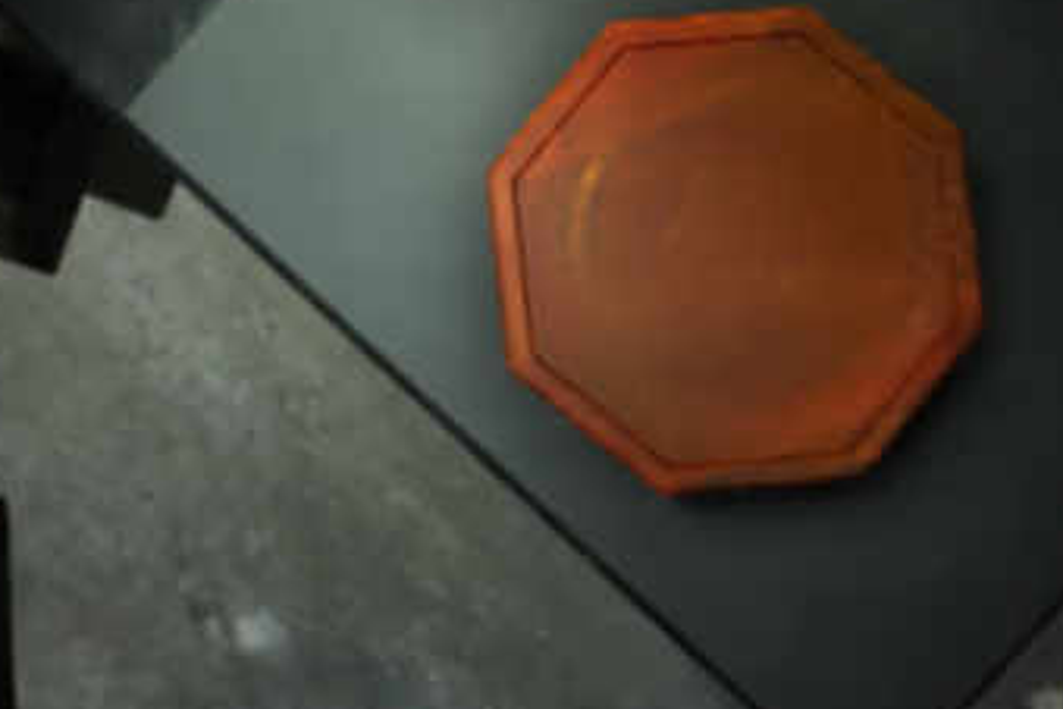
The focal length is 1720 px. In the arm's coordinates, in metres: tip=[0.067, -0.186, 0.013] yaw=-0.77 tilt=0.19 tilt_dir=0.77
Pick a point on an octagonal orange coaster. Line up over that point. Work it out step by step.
Octagonal orange coaster: pixel (663, 290)
Where the gripper would land: (532, 485)
Gap right in the picture ≈ 0.017 m
Gap up in the picture ≈ 0.027 m
Picture right, in the arm's axes = (cos(yaw), sin(yaw)) = (cos(-0.77), sin(-0.77)) = (0.718, -0.696)
Picture up, in the arm's axes = (-sin(yaw), cos(yaw)) = (0.696, 0.718)
Move = gap right · picture right + gap up · picture up = 0.017 · (0.718, -0.696) + 0.027 · (0.696, 0.718) = (0.031, 0.008) m
New position = tip + move = (0.067, -0.186) + (0.031, 0.008) = (0.098, -0.178) m
Distance to move = √(0.031² + 0.008²) = 0.032 m
Lined up before moving (within 0.02 m)? 0.032 ≥ 0.02, so no
